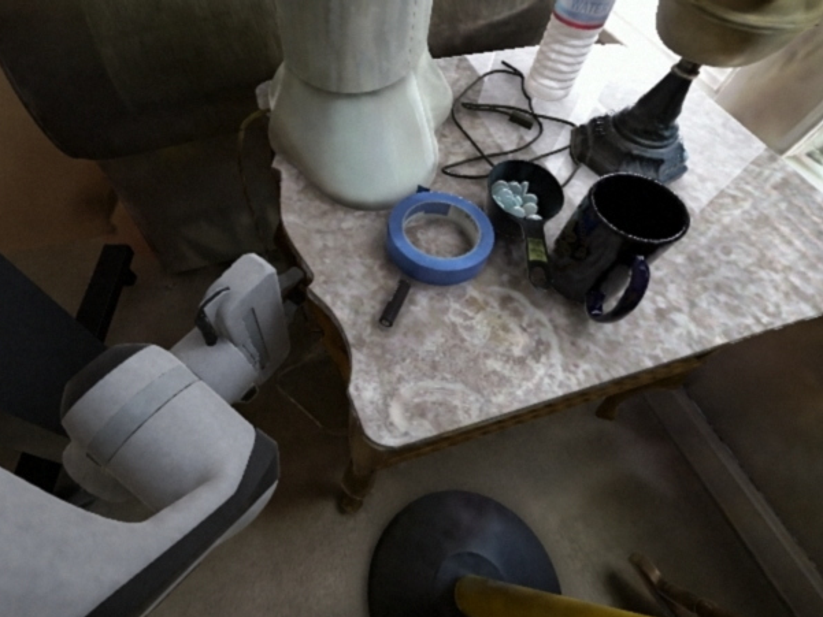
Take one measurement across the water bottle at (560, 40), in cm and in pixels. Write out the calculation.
Real size ≈ 6.5 cm
Edges: (543, 32), (588, 55)
Apparent size = √((588 − 543)² + (55 − 32)²) = 51 px
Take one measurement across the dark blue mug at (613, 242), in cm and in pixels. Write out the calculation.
Real size ≈ 7.9 cm
Edges: (571, 214), (649, 266)
Apparent size = √((649 − 571)² + (266 − 214)²) = 94 px
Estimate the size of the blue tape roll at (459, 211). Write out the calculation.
Real size ≈ 10.6 cm
Edges: (390, 214), (484, 261)
Apparent size = √((484 − 390)² + (261 − 214)²) = 105 px
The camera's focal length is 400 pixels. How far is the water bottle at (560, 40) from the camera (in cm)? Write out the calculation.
Depth = focal length × real size ÷ apparent size = 400 × 6.5 ÷ 51 = 51.0 cm
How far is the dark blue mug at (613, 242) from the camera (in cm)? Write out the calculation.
Depth = focal length × real size ÷ apparent size = 400 × 7.9 ÷ 94 = 33.6 cm
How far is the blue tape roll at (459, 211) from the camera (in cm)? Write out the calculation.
Depth = focal length × real size ÷ apparent size = 400 × 10.6 ÷ 105 = 40.4 cm
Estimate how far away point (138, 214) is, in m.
0.866
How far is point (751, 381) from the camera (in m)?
0.726
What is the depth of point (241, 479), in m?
0.295
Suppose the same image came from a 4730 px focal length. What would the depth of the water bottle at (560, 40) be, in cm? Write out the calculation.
Depth = focal length × real size ÷ apparent size = 4730 × 6.5 ÷ 51 = 602.8 cm
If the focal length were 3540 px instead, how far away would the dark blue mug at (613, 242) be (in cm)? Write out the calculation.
Depth = focal length × real size ÷ apparent size = 3540 × 7.9 ÷ 94 = 297.5 cm
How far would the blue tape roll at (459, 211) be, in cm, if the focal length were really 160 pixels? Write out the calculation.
Depth = focal length × real size ÷ apparent size = 160 × 10.6 ÷ 105 = 16.2 cm
